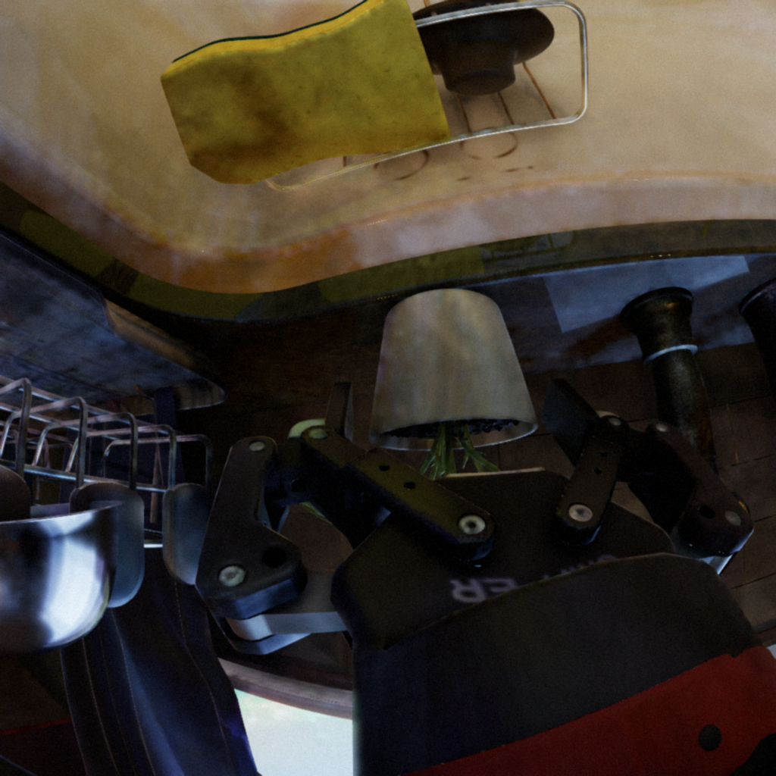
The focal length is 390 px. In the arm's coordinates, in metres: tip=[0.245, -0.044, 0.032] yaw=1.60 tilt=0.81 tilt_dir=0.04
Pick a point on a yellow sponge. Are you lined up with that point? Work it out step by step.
Yellow sponge: at (387, 92)
Going straight down, the gripper lands at: (439, 308)
Error right in the image ≈ -0.026 m
Error up in the image ≈ 0.083 m
Image right, in the arm's axes = (cos(yaw), sin(yaw)) = (cos(1.60), sin(1.60)) = (-0.029, 1.000)
Image up, in the arm's axes = (-sin(yaw), cos(yaw)) = (-1.000, -0.029)
Move = error right × image right + error up × image up = -0.026 × (-0.029, 1.000) + 0.083 × (-1.000, -0.029) = (-0.082, -0.028) m
Goal = tip + move = (0.245, -0.044) + (-0.082, -0.028) = (0.163, -0.072) m
Length of the move = √((-0.082)² + (-0.028)²) = 0.087 m
Lined up (within 0.02 m)? 0.087 ≥ 0.02, so no
